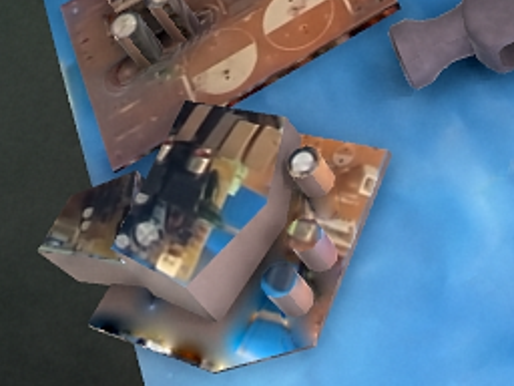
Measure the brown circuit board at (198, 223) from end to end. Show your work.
Real size ≈ 10.4 cm
Opposite edges: (96, 185), (343, 277)
Apparent size = √((343 - 96)² + (277 - 185)²) = 264 px
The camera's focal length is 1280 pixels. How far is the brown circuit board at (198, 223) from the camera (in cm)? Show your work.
Depth = focal length × real size / apparent size = 1280 × 10.4 / 264 = 50.4 cm
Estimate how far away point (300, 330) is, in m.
0.49
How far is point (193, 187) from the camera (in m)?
0.49
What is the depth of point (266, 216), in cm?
49.0
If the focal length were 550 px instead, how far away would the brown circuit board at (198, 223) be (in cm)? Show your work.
Depth = focal length × real size / apparent size = 550 × 10.4 / 264 = 21.7 cm
